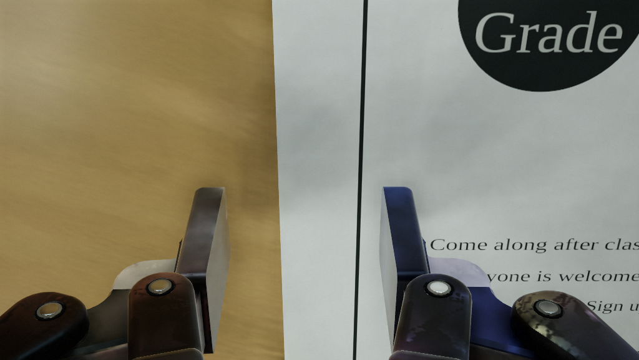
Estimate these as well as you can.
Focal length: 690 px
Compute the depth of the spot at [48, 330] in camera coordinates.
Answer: Estimated at 11.7 cm.
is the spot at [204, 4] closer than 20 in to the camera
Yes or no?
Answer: Yes.
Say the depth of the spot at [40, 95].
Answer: Approximately 17.1 cm.
